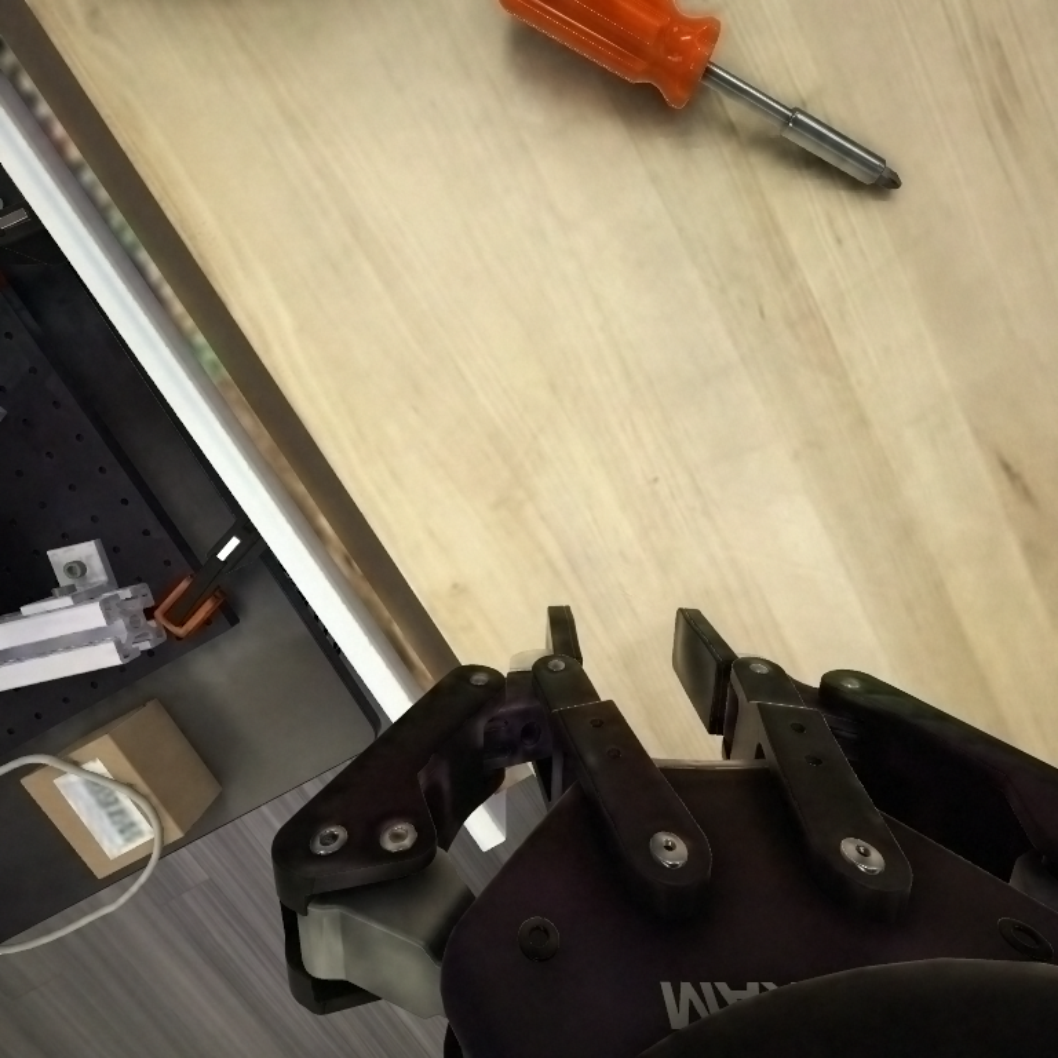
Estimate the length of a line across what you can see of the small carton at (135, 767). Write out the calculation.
Actual size ≈ 10.1 cm
Edges: (104, 724), (184, 834)
Size in pixels = √((184 - 104)² + (834 - 724)²) = 136 px
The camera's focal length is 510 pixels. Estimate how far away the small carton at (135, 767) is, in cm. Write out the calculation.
Distance = focal length · actual size / size in pixels = 510 · 10.1 / 136 = 37.9 cm
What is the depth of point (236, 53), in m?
0.216
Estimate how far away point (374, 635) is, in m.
0.324
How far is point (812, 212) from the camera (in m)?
0.235
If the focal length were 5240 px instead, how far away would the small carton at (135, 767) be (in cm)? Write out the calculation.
Distance = focal length · actual size / size in pixels = 5240 · 10.1 / 136 = 389.1 cm
